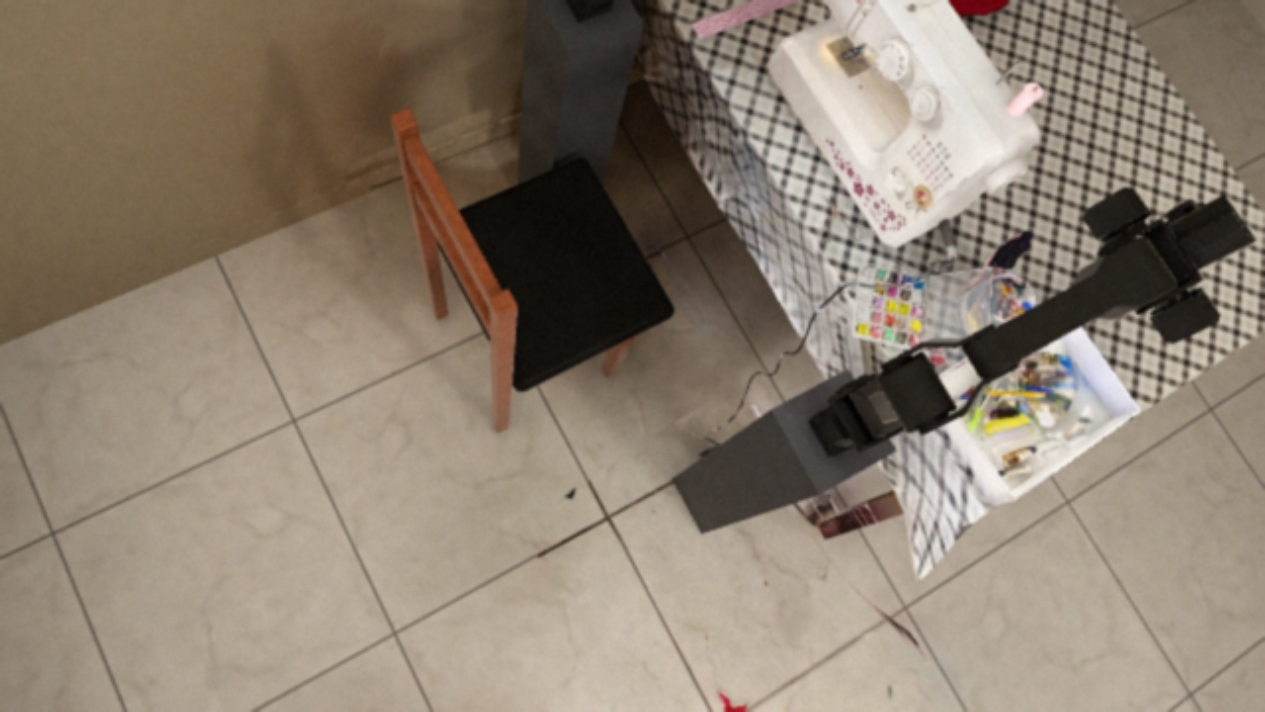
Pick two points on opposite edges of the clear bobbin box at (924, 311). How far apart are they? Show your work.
Actual span ≈ 19.8 cm
Opposite edges: (851, 323), (990, 301)
Apparent span = √((990 − 851)² + (323 − 301)²) = 141 px
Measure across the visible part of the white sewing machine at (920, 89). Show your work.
Actual span ≈ 28.6 cm
Opposite edges: (823, 154), (982, 49)
Apparent span = √((982 − 823)² + (154 − 49)²) = 191 px
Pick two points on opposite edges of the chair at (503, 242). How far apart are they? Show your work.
Actual span ≈ 41.0 cm
Opposite edges: (427, 283), (605, 189)
Apparent span = √((605 − 427)² + (283 − 189)²) = 201 px
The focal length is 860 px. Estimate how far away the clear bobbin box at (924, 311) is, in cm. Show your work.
Distance from the camera = focal length × actual span / apparent span = 860 × 19.8 / 141 = 120.8 cm
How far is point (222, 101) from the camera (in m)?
1.52
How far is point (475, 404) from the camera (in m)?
1.96
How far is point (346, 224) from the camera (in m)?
2.03
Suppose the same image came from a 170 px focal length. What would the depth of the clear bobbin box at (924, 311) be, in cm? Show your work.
Distance from the camera = focal length × actual span / apparent span = 170 × 19.8 / 141 = 23.9 cm
